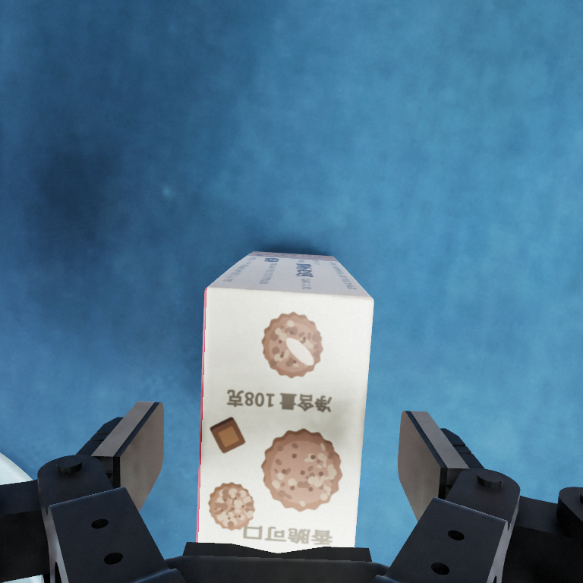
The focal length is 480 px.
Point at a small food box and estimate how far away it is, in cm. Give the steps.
Location: (313, 386)
Opposite edges: (201, 397), (365, 408)
Size in pixels = √((365 - 201)² + (408 - 397)²) = 164 px
Actual size ≈ 4.7 cm
Distance from the camera = focal length × actual size / size in pixels = 480 × 4.7 / 164 = 13.8 cm
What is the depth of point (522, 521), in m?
0.097
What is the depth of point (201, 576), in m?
0.073
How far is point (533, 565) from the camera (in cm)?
9.5
